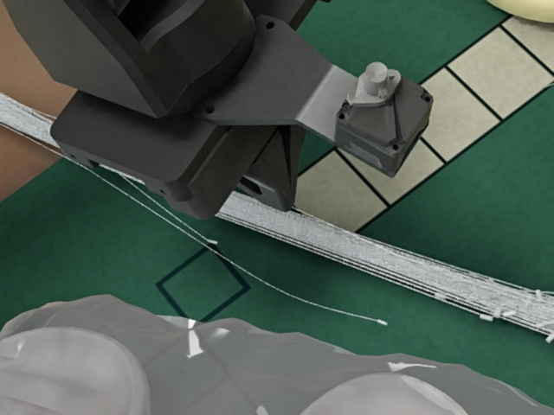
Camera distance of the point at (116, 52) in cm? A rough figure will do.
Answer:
around 58 cm
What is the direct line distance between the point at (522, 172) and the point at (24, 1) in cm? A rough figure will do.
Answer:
around 25 cm
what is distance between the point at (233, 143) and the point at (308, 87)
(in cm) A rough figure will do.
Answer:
around 4 cm
